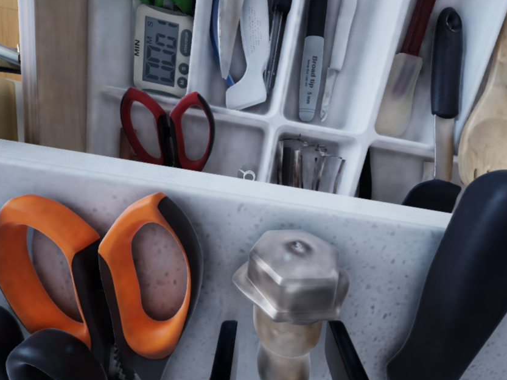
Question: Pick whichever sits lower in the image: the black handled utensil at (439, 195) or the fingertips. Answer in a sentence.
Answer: In the image, the fingertips appear lower than the black handled utensil at (439, 195).

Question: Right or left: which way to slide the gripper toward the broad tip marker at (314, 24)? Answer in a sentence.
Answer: It's right for the broad tip marker.

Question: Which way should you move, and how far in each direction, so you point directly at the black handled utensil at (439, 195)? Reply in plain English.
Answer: 182 millimetres to the right and 30 millimetres up in the end effector's frame.

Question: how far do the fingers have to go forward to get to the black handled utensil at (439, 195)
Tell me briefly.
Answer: Approximately 118 millimetres.

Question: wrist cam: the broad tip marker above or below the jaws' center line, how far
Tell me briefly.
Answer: Roughly 209 millimetres up.

